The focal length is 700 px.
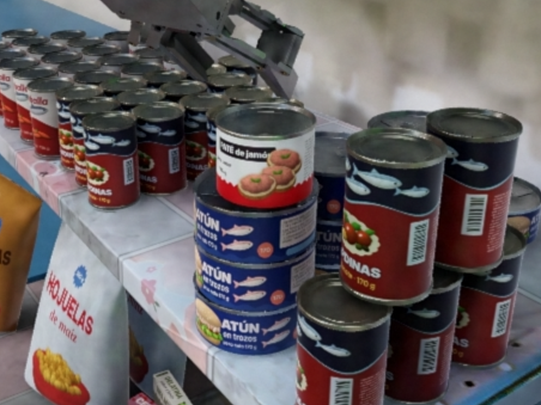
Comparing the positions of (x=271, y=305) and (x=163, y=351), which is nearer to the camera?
(x=271, y=305)

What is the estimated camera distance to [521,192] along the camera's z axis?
66.4 centimetres

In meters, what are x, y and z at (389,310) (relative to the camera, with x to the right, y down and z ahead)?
(0.066, 0.059, 0.403)

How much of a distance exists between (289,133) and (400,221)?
0.102 meters

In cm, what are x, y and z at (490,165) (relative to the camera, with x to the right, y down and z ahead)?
(12.5, -2.2, 41.1)

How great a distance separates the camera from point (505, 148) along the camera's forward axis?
0.409 meters

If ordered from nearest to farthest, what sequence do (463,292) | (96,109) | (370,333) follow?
1. (370,333)
2. (463,292)
3. (96,109)

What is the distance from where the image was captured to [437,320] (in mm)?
434

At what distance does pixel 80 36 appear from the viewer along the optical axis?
1.020 m

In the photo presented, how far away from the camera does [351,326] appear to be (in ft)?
1.272

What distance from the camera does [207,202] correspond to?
0.470 metres

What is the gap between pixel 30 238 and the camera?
100.5cm

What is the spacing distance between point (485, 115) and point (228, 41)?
0.553ft

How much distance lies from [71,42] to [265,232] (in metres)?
0.665

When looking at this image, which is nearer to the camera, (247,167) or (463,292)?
(247,167)

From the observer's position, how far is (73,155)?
77.0 cm

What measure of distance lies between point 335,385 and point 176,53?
0.267m
